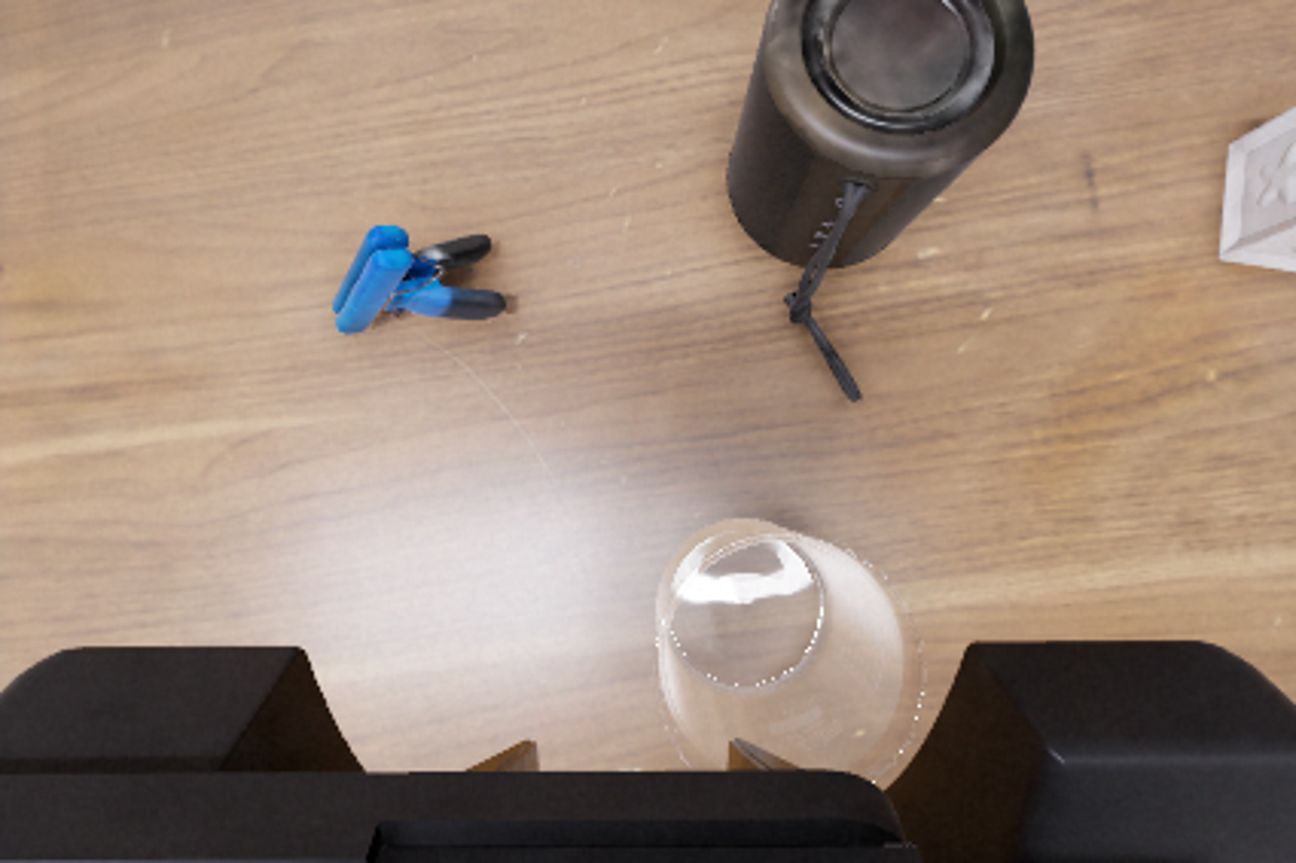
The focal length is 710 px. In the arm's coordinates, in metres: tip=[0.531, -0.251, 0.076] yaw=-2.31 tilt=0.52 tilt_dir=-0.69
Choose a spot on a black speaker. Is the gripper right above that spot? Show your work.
Black speaker: at (821, 120)
Going straight down, the gripper lands at: (640, 622)
Error right in the picture ≈ 0.055 m
Error up in the picture ≈ 0.160 m
Picture right, in the arm's axes = (cos(yaw), sin(yaw)) = (cos(-2.31), sin(-2.31)) = (-0.674, -0.739)
Picture up, in the arm's axes = (-sin(yaw), cos(yaw)) = (0.739, -0.674)
Move = error right × picture right + error up × picture up = 0.055 × (-0.674, -0.739) + 0.160 × (0.739, -0.674) = (0.081, -0.148) m
New position = tip + move = (0.531, -0.251) + (0.081, -0.148) = (0.612, -0.399) m
Length of the move = √(0.081² + (-0.148)²) = 0.169 m
Lined up (within 0.02 m)? 0.169 ≥ 0.02, so no
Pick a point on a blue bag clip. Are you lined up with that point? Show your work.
Blue bag clip: at (379, 282)
Going straight down, the gripper lands at: (640, 622)
Error right in the picture ≈ -0.090 m
Error up in the picture ≈ 0.127 m
Picture right, in the arm's axes = (cos(yaw), sin(yaw)) = (cos(-2.31), sin(-2.31)) = (-0.674, -0.739)
Picture up, in the arm's axes = (-sin(yaw), cos(yaw)) = (0.739, -0.674)
Move = error right × picture right + error up × picture up = -0.090 × (-0.674, -0.739) + 0.127 × (0.739, -0.674) = (0.155, -0.019) m
New position = tip + move = (0.531, -0.251) + (0.155, -0.019) = (0.686, -0.270) m
Length of the move = √(0.155² + (-0.019)²) = 0.156 m
Lined up (within 0.02 m)? 0.156 ≥ 0.02, so no
